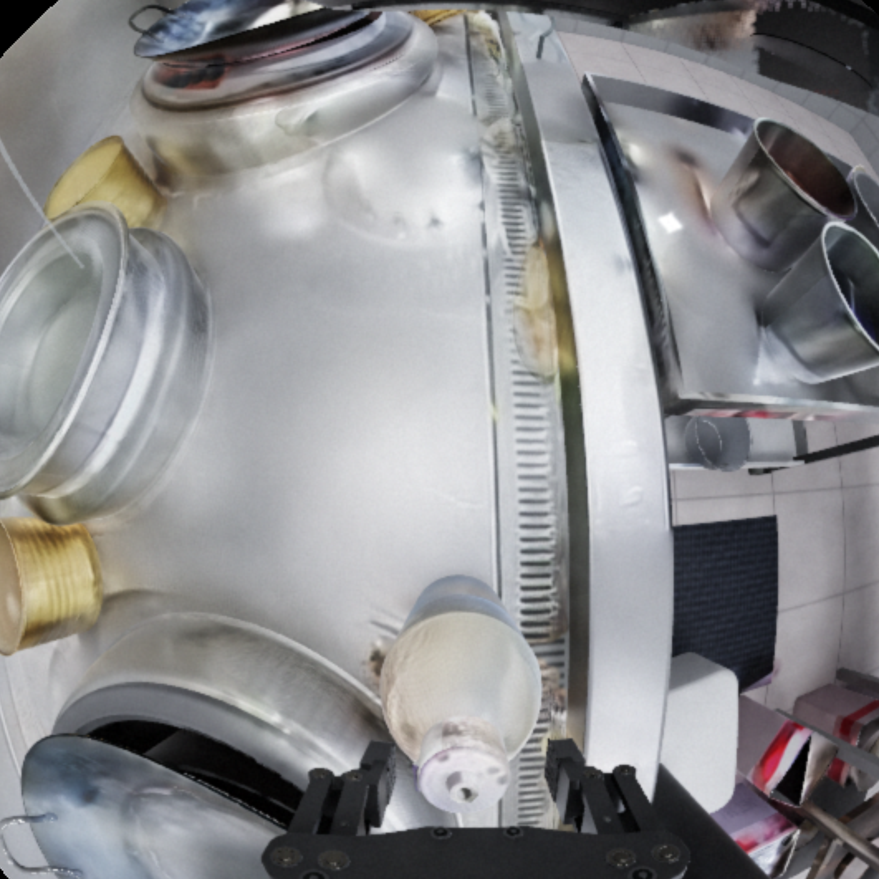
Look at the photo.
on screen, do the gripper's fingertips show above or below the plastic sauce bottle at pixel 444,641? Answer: below
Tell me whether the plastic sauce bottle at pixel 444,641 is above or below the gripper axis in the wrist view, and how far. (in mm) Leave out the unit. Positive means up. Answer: 31
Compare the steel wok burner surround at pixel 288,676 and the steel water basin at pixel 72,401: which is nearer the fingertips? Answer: steel wok burner surround
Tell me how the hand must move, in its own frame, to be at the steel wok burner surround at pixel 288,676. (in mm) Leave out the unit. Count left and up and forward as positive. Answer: (163, -63, 226)
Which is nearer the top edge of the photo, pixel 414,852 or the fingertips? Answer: the fingertips
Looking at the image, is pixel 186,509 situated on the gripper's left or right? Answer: left
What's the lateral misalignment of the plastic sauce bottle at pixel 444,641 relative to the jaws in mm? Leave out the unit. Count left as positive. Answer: 11
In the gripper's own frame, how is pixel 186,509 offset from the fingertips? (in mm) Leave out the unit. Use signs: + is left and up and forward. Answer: (309, 92, 268)
